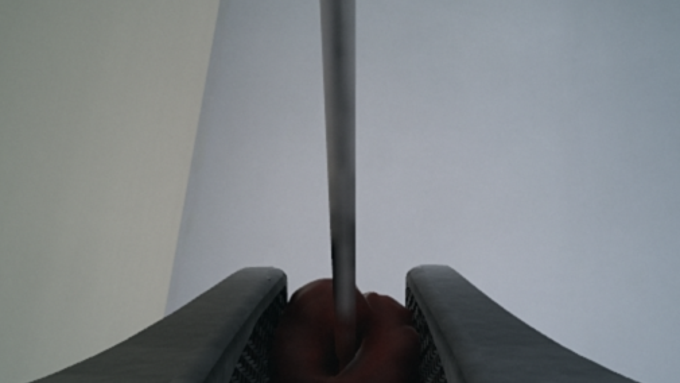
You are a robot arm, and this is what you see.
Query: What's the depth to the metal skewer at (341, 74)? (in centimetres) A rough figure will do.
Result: 5 cm
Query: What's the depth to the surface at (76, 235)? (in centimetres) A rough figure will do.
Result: 28 cm
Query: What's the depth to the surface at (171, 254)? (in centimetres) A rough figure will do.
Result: 40 cm
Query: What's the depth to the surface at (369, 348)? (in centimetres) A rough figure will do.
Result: 8 cm
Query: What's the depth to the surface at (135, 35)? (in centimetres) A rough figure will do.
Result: 34 cm
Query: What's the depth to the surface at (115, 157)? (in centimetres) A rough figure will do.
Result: 32 cm
